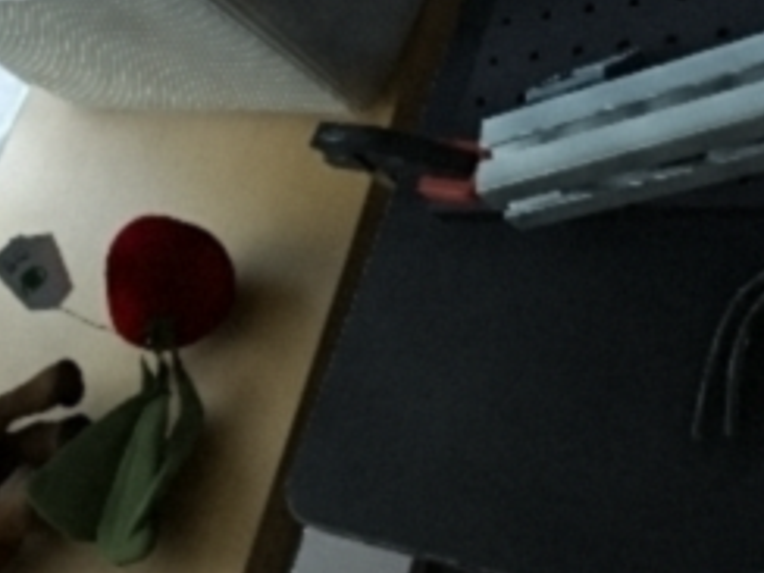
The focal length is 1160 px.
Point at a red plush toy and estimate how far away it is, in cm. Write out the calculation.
Pixel: (108, 464)
Edges: (84, 541), (194, 225)
Apparent size = √((194 - 84)² + (541 - 225)²) = 335 px
Real size ≈ 17.6 cm
Distance = focal length · real size / apparent size = 1160 · 17.6 / 335 = 60.9 cm
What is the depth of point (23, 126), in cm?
97.8
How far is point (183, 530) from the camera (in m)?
0.605
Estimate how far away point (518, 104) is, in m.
0.579
